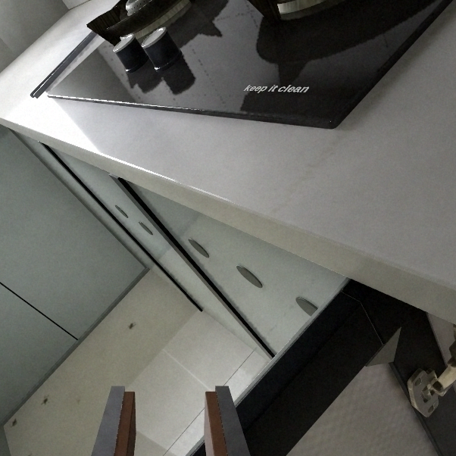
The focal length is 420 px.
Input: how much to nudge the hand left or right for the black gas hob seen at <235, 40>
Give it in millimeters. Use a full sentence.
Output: Compared with the fingertips, the black gas hob seen at <235, 40> sits off to the side by 74 mm to the right.
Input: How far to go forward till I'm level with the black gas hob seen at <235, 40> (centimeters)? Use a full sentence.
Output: The black gas hob seen at <235, 40> lies ahead of the gripper tips, along the gripper axis, by 40.2 cm.
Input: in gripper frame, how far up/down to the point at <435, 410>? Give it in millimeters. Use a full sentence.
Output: In the tool frame, the vertical correction needed to align with the point at <435, 410> is 142 mm down.
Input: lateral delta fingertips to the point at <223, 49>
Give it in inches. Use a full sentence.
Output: Centering the tool tip on the point at <223, 49> calls for a sideways translation of 2.4 in to the right.
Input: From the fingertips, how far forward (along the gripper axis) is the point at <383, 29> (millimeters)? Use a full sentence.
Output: Along the gripper's pointing direction, the point at <383, 29> lies ahead of the fingertips by 238 mm.
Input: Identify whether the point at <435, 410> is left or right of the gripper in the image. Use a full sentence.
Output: In this image, the point at <435, 410> sits on the gripper's right.
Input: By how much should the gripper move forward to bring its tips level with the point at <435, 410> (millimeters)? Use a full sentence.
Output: Measured along the approach axis, the fingertips are short of the point at <435, 410> by 182 mm.
